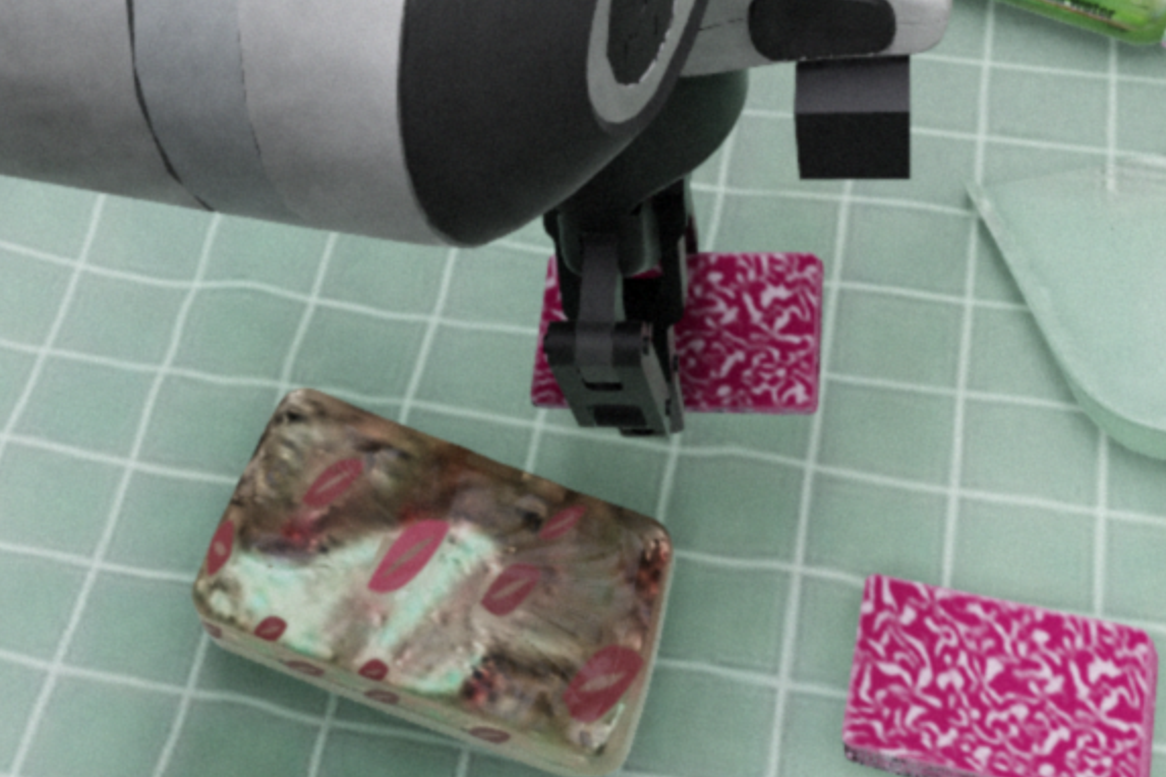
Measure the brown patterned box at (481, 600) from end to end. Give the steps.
Actual size ~ 14.8 cm
Edges: (227, 504), (653, 666)
Apparent size = sqrt((653 - 227)**2 + (666 - 504)**2) = 456 px
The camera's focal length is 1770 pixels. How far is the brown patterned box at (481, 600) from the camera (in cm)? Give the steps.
Depth = focal length * actual size / apparent size = 1770 * 14.8 / 456 = 57.4 cm
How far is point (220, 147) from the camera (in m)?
0.279
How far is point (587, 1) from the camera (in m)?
0.266
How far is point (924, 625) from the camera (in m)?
0.561
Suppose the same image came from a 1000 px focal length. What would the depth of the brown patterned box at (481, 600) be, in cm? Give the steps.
Depth = focal length * actual size / apparent size = 1000 * 14.8 / 456 = 32.5 cm
